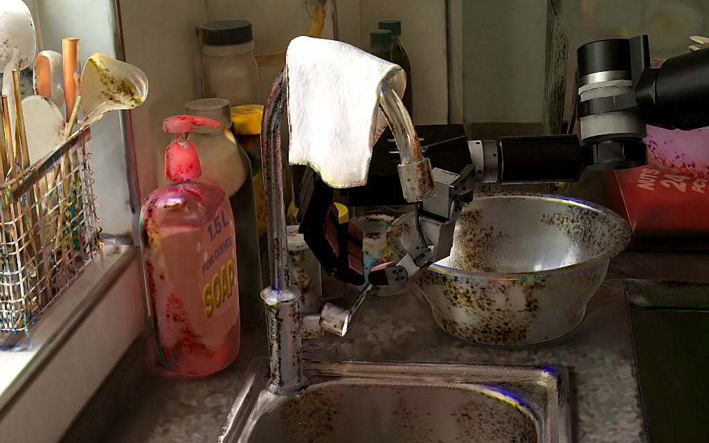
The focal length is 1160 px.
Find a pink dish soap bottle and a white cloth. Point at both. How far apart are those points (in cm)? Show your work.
Pink dish soap bottle: pixel (204, 230), depth ≈ 121.7 cm
White cloth: pixel (326, 79), depth ≈ 104.9 cm
Offset in the image plane ≈ 19.1 cm
Depth offset = 121.7 - 104.9 = 16.8 cm
Distance = sqrt(offset in the image plane^2 + depth offset^2) = sqrt(19.1^2 + 16.8^2) = 25.4 cm
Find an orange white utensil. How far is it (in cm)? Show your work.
Position in the image: (48, 68)
Opposite edges: (47, 50), (48, 98)
Size in pixels = sqrt((48 - 47)^2 + (98 - 50)^2) = 48 px
Actual size ≈ 5.0 cm
Distance = focal length * actual size / size in pixels = 1160 * 5.0 / 48 = 120.8 cm
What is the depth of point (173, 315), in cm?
124.4
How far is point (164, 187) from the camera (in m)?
1.258
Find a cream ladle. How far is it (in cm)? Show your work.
Position in the image: (105, 89)
Opposite edges: (81, 91), (146, 95)
Size in pixels = sqrt((146 - 81)^2 + (95 - 91)^2) = 65 px
Actual size ≈ 6.6 cm
Distance = focal length * actual size / size in pixels = 1160 * 6.6 / 65 = 117.8 cm
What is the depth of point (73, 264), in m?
1.162
